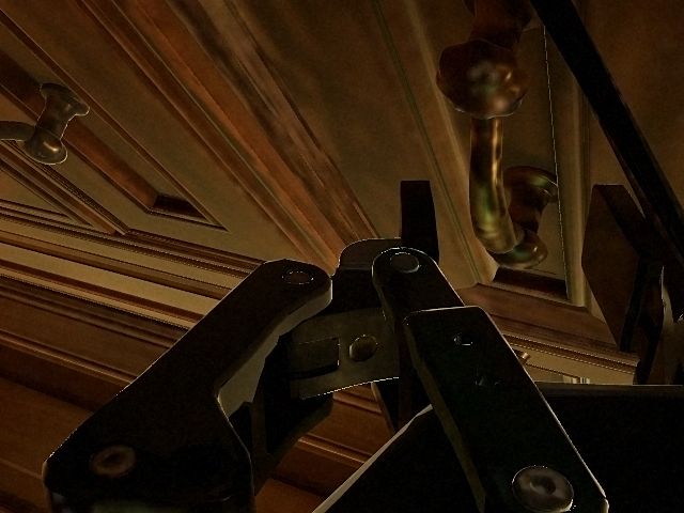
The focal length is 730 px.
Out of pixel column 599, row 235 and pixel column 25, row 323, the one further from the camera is pixel column 25, row 323.
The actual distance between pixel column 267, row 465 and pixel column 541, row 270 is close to one hundred eighty-five millimetres.
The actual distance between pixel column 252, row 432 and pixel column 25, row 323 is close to seven hundred sixty-one millimetres.
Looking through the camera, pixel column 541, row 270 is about two hundred seventy-five millimetres away.
